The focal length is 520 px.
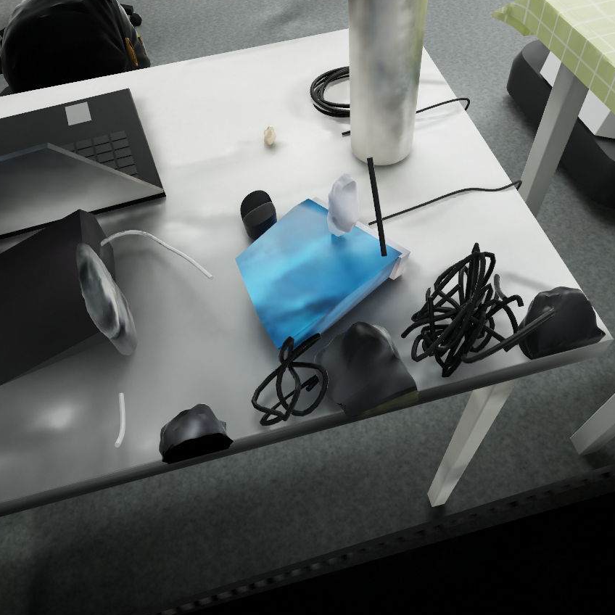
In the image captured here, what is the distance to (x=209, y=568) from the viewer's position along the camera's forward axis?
3.556 ft

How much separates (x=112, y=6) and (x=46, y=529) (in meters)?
1.086

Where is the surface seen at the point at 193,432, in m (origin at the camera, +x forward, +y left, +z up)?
(0.424, 0.093, -0.102)

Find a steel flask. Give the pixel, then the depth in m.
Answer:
(375,88), 0.547 m

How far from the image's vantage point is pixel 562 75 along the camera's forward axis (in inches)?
35.00

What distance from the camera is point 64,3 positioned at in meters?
0.851

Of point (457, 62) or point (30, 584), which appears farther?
point (457, 62)

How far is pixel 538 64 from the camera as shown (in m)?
1.635

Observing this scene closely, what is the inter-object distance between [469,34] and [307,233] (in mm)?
2007

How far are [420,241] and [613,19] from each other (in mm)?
529

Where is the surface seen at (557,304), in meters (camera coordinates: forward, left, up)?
(0.451, -0.221, 0.002)

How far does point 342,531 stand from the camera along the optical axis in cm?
110.0

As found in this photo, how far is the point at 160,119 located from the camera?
72.5 centimetres

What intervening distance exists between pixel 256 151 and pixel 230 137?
0.048m

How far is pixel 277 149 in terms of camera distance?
26.33 inches

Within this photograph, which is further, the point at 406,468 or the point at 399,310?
the point at 406,468

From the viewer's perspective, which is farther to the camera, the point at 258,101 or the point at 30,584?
the point at 30,584

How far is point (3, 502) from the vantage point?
45.0 cm
